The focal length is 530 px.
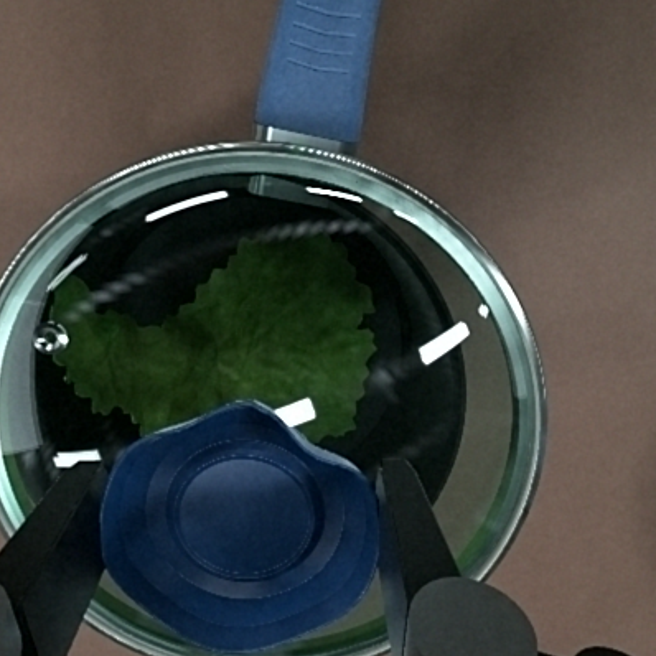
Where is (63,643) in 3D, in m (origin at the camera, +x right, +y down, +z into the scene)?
(-0.049, 0.058, 0.092)

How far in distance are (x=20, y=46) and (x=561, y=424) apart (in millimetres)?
314

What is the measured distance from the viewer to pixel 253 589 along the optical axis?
12.5cm

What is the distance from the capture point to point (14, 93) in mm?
234

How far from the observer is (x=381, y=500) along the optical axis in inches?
4.35

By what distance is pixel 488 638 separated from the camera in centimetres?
7.2

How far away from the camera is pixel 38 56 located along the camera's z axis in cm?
23.1

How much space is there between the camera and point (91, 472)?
0.11 meters

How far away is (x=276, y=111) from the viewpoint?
161 mm

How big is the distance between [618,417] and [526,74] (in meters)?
0.18

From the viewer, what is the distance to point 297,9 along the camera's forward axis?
0.15 meters

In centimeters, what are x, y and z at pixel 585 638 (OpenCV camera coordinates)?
(15.2, 18.6, 31.3)

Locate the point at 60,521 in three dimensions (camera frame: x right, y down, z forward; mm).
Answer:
(-51, 37, 95)

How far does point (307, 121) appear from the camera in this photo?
0.16m

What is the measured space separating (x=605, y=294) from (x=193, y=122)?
213 millimetres
